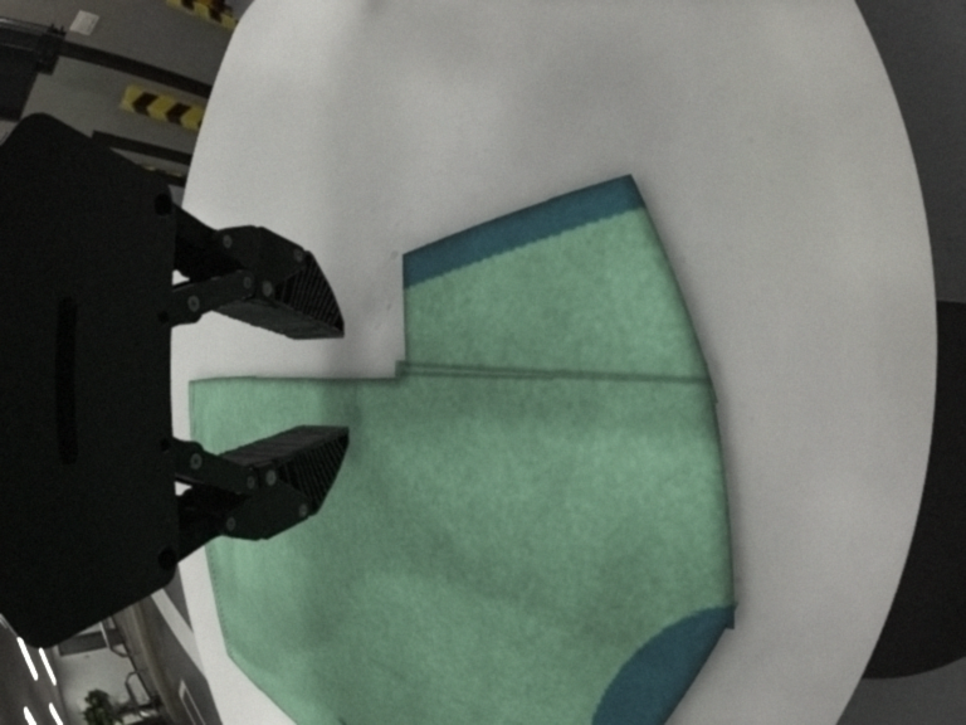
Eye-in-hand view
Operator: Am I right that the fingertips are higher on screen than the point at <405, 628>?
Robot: Yes.
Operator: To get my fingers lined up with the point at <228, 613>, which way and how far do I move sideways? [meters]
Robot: Left: 0.174 m.
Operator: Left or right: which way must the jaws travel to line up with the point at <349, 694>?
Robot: Left.
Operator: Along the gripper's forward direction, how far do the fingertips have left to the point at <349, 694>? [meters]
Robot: Approximately 0.019 m.
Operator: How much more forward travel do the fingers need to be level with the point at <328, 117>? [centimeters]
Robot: Approximately 3.1 cm.
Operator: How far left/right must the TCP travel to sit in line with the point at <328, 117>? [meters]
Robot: Left: 0.027 m.
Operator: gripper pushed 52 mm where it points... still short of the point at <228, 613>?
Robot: Yes.
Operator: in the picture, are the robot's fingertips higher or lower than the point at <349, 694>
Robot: Higher.
